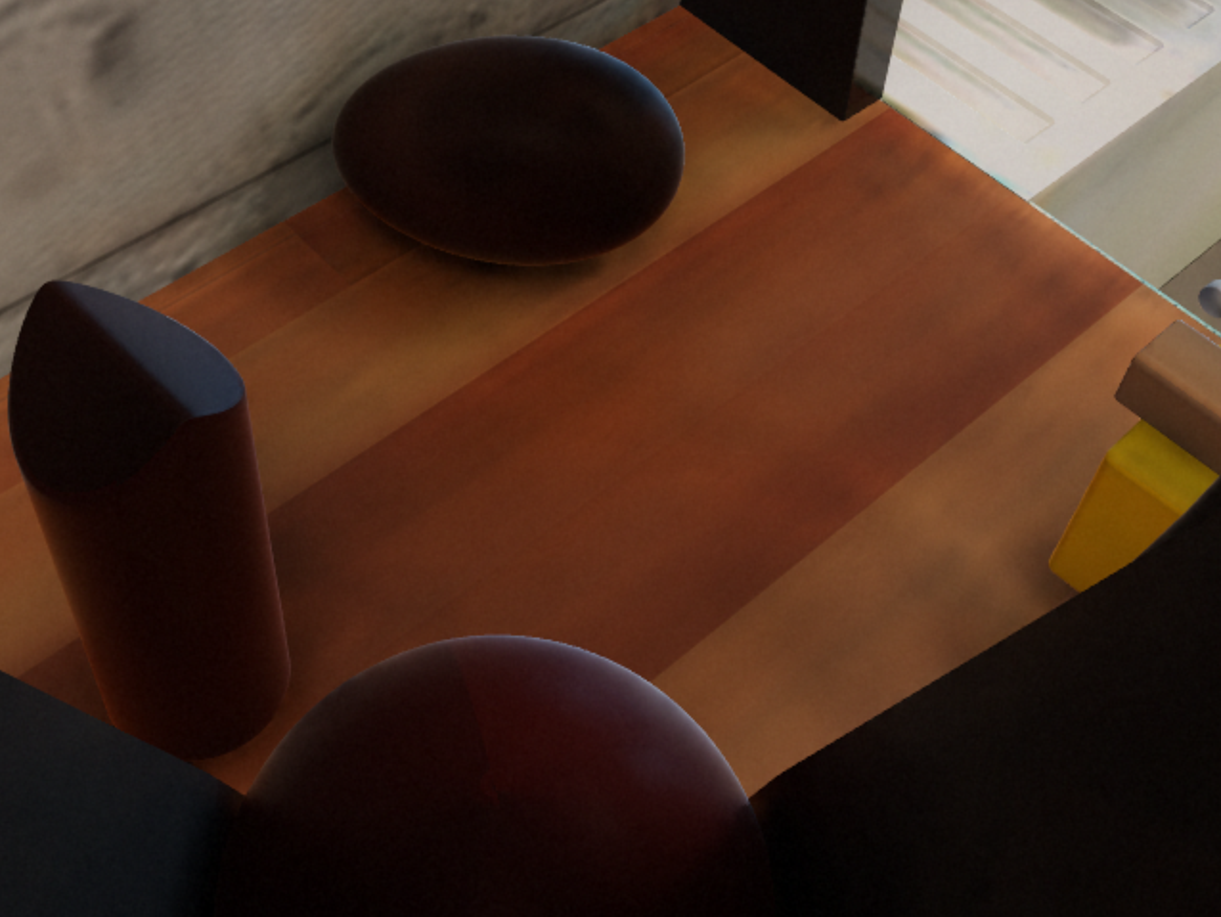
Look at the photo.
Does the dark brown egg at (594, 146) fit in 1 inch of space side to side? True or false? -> false
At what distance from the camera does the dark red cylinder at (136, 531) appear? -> 7.2 inches
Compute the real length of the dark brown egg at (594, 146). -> 2.3 inches
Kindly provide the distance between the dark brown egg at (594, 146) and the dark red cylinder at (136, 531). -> 4.3 inches
